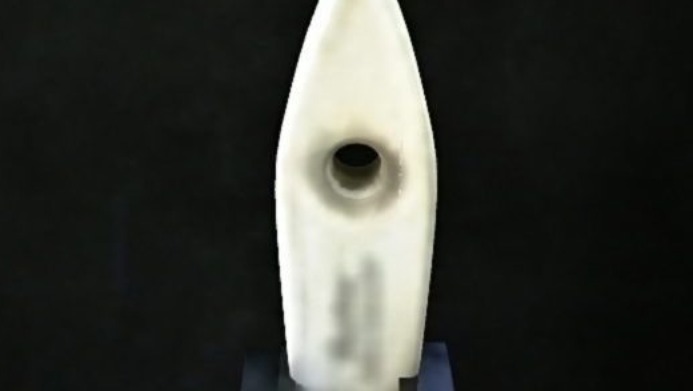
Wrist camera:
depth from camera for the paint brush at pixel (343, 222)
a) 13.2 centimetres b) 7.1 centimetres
a)

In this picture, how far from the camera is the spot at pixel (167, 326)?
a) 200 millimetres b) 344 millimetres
a)

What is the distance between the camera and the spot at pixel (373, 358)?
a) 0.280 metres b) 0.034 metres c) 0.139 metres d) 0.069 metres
c)

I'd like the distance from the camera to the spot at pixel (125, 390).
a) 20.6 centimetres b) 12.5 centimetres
a)

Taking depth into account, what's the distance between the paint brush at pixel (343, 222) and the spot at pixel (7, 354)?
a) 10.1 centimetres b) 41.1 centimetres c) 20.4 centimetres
a)

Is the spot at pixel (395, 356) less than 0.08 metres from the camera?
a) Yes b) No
b)

